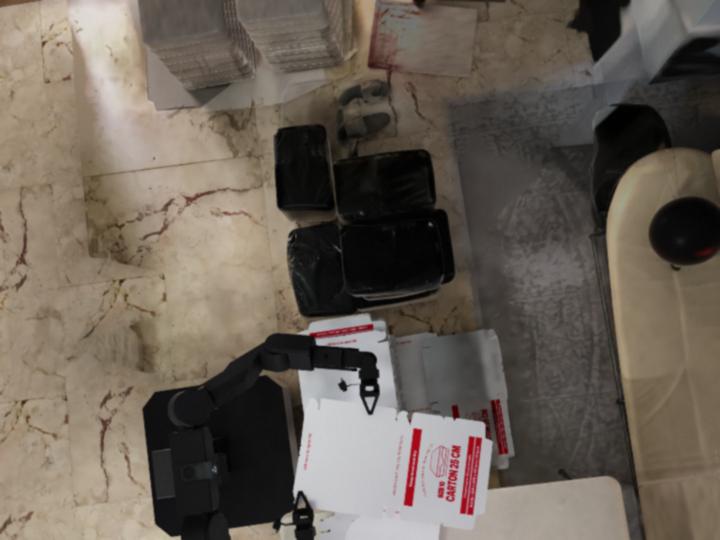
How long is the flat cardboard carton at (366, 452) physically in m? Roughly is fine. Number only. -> 0.6
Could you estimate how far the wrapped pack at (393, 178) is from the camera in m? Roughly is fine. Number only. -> 3.3
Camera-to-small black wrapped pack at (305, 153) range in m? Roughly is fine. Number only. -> 3.8
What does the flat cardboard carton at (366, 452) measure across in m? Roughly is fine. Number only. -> 0.3
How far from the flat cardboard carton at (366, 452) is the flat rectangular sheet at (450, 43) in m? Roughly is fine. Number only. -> 2.1
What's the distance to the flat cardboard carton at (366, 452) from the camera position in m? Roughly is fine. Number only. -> 2.9
